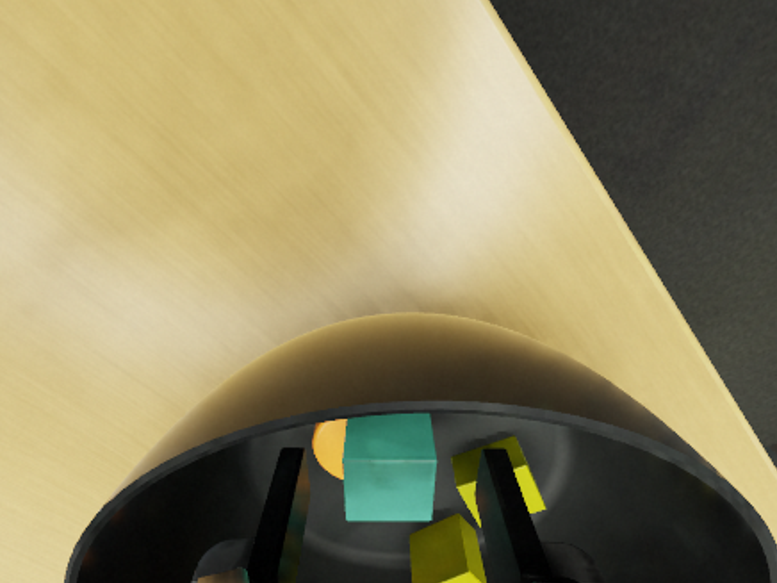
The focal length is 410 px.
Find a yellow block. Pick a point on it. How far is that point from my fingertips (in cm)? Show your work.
Where the fingertips would meet: pixel (392, 463), depth: about 12.7 cm
Yellow block: pixel (442, 542), depth: about 17.1 cm
Forward = object depth - fingertip depth = 17.1 - 12.7 = 4.4 cm
Right of the fingertips: about 2.2 cm
Down from the fingertips: about 4.7 cm
Distance = sqrt(forward^2 + right^2 + down^2) = sqrt(4.4^2 + 2.2^2 + 4.7^2) = 6.8 cm
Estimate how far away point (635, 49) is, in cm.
93.2
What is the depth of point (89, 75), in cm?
10.4
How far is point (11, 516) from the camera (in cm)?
18.9
